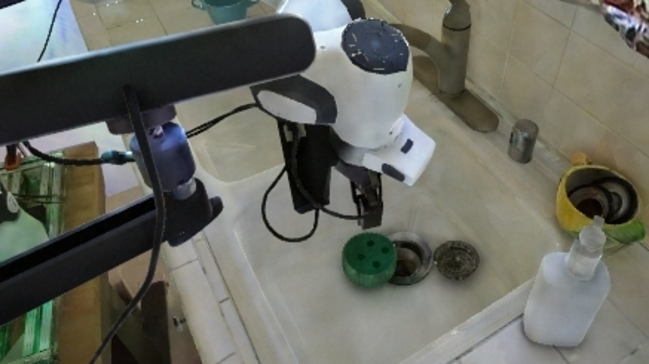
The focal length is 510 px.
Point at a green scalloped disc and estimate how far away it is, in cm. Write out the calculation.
Location: (369, 256)
Opposite edges: (341, 260), (396, 260)
Apparent size = 396 - 341 = 55 px
True size ≈ 9.9 cm
Depth = focal length · true size / apparent size = 510 · 9.9 / 55 = 91.8 cm
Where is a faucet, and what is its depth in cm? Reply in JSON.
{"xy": [449, 60], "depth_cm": 92.9}
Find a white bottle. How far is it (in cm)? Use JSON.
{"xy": [568, 306], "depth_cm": 58.6}
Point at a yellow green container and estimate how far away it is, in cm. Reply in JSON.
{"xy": [585, 170], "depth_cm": 79.0}
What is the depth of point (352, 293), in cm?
91.9
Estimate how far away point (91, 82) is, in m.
0.217
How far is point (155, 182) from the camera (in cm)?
24.4
